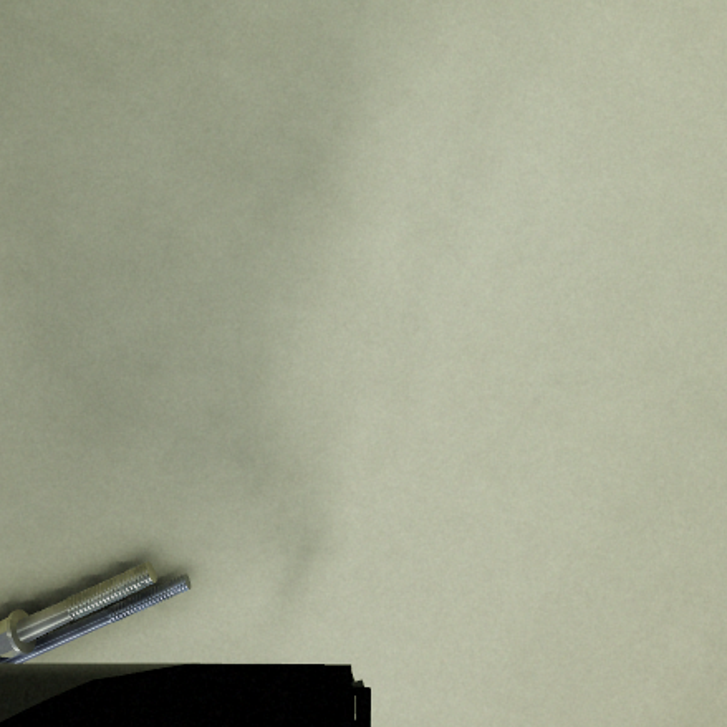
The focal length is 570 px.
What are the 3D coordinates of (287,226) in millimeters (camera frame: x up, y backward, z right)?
(33, -137, -18)

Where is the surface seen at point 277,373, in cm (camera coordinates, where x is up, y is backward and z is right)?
(-0.3, -14.6, -2.2)

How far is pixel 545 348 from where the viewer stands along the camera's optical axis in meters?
0.159

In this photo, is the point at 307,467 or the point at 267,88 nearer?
the point at 267,88

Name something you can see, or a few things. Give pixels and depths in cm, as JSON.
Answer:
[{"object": "thick silver bolt", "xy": [24, 630], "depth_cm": 14.3}]

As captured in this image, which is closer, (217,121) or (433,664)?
(217,121)

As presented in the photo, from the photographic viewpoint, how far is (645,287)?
0.159 metres

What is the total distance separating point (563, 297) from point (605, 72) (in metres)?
0.056

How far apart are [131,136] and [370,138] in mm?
53

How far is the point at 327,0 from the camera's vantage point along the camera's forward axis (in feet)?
0.411

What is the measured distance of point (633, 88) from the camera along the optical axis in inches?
5.65

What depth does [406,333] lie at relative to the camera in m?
0.150

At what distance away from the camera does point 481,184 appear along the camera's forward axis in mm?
143

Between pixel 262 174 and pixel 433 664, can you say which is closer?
pixel 262 174

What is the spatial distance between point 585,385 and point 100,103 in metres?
0.141

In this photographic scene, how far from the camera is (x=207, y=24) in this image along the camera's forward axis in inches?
4.82

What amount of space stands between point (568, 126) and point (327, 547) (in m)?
0.129

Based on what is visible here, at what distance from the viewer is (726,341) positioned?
0.169 meters
